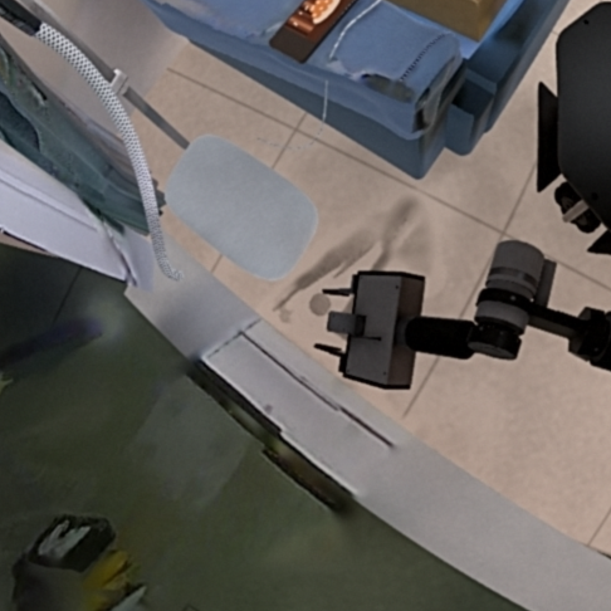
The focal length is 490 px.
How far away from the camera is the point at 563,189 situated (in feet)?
3.13

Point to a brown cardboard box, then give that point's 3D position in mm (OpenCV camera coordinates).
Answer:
(464, 14), at (278, -500, 716)

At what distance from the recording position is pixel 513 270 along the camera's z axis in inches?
18.27

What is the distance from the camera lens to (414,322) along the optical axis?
0.55m

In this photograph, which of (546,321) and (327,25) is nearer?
(546,321)

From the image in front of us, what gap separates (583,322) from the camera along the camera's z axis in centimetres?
44.6

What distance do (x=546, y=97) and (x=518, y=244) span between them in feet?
2.34

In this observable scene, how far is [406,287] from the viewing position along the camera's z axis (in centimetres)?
57.8

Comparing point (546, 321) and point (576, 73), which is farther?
point (576, 73)

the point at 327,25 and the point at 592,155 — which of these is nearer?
the point at 327,25

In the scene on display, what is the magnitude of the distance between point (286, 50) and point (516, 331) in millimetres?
536

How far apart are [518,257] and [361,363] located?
0.24m

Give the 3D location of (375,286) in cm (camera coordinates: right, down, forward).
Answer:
(8.6, -2.4, 60.8)

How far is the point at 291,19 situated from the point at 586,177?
1.944ft

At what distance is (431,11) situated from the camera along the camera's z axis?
768mm

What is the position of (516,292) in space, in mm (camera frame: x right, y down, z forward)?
(208, -7, 460)

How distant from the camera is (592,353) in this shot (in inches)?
17.46

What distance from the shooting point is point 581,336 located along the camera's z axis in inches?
17.80
